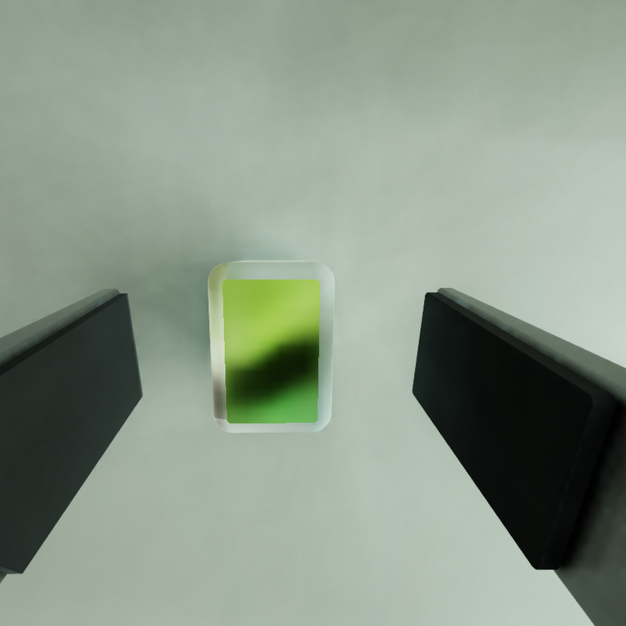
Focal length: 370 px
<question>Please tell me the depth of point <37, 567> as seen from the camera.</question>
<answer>It's 15.3 centimeters away.</answer>
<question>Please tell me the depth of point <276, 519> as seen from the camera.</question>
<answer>It's 16.0 centimeters away.</answer>
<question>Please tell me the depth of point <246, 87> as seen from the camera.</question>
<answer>It's 13.4 centimeters away.</answer>
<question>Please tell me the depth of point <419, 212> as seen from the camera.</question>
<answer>It's 14.7 centimeters away.</answer>
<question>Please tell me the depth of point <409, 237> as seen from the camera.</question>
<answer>It's 14.8 centimeters away.</answer>
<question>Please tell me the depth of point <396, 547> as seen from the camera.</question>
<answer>It's 16.8 centimeters away.</answer>
